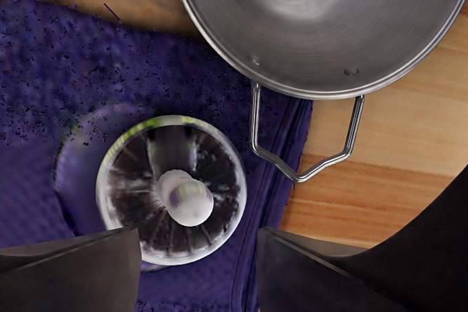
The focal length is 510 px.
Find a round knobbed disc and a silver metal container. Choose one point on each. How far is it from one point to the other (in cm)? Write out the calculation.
Round knobbed disc: at (170, 180), depth ≈ 14.8 cm
Silver metal container: at (251, 34), depth ≈ 16.5 cm
Difference in the image plane ≈ 5.4 cm
Depth difference = 16.5 − 14.8 = 1.7 cm
Distance = √(difference in the image plane² + depth difference²) = √(5.4² + 1.7²) = 5.7 cm
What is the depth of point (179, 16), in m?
0.169
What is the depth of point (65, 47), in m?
0.154
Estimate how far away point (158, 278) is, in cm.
17.8
